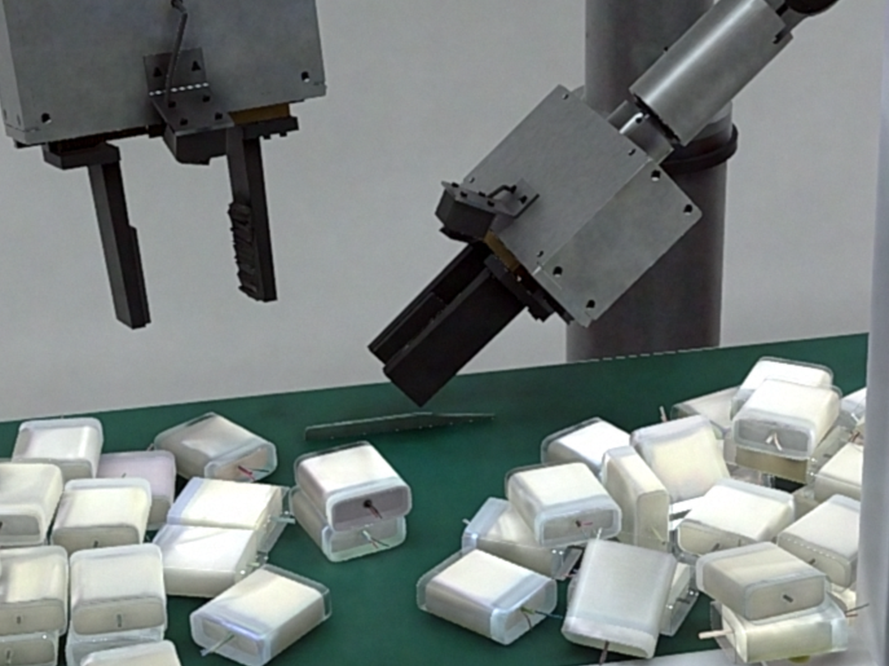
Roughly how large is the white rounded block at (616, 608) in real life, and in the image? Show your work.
Physical size ≈ 6.1 cm
Edge pixels: (601, 665), (636, 535)
Size in the image = √((636 - 601)² + (665 - 535)²) = 135 px
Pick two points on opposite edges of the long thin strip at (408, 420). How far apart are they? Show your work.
Physical size ≈ 9.2 cm
Edge pixels: (304, 433), (471, 413)
Size in the image = √((471 - 304)² + (433 - 413)²) = 168 px
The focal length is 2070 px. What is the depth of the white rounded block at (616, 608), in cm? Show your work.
Distance = focal length · physical size / size in the image = 2070 · 6.1 / 135 = 93.5 cm
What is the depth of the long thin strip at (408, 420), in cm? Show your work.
Distance = focal length · physical size / size in the image = 2070 · 9.2 / 168 = 113.4 cm
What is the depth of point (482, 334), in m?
1.09
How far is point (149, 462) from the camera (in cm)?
105.9
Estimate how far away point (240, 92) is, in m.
0.94
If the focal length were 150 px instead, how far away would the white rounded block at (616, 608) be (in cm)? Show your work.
Distance = focal length · physical size / size in the image = 150 · 6.1 / 135 = 6.8 cm
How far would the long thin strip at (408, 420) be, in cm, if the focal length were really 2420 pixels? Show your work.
Distance = focal length · physical size / size in the image = 2420 · 9.2 / 168 = 132.5 cm
